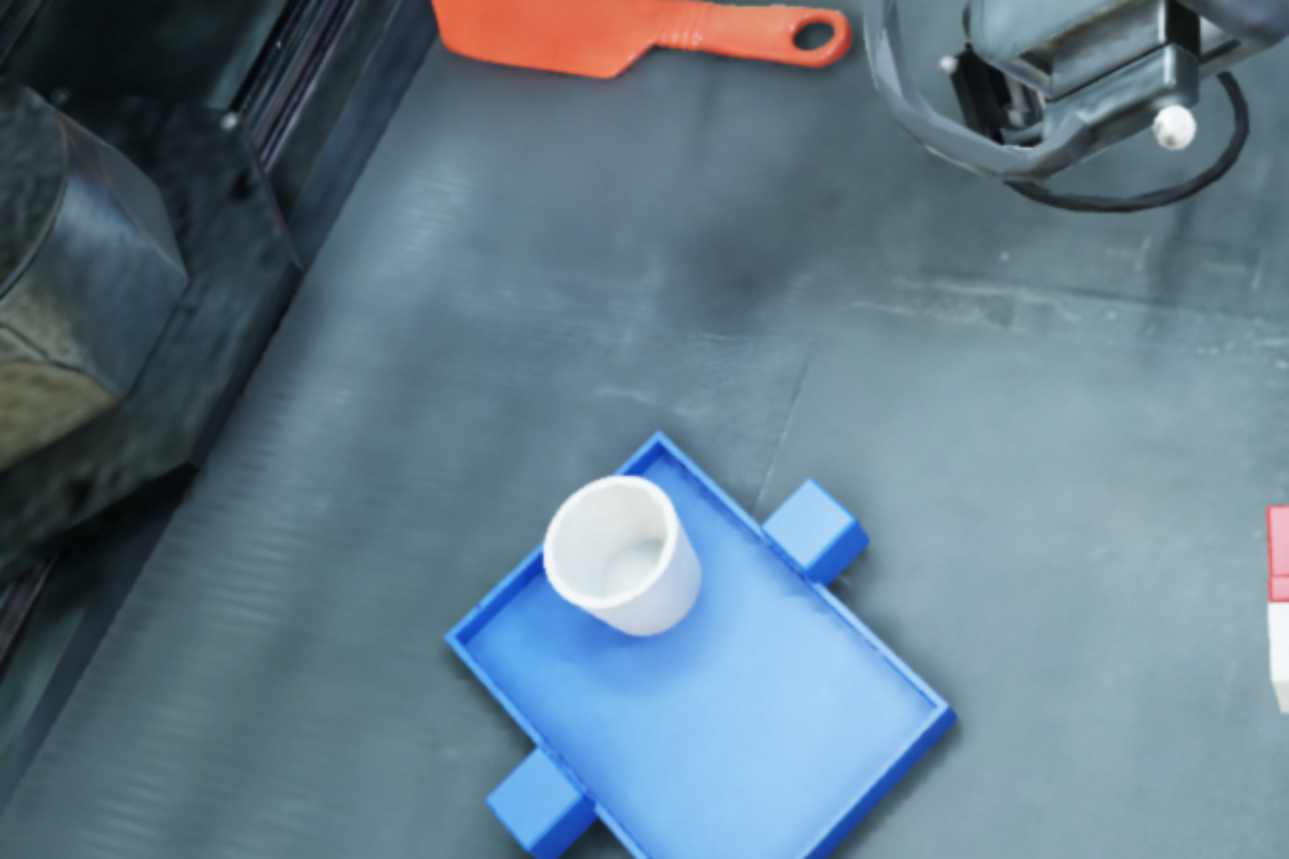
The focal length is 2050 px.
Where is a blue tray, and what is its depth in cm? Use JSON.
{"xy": [778, 767], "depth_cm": 64.8}
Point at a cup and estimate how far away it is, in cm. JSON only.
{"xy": [592, 550], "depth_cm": 68.8}
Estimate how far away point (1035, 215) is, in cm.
74.3
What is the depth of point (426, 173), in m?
0.82
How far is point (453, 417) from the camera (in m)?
0.76
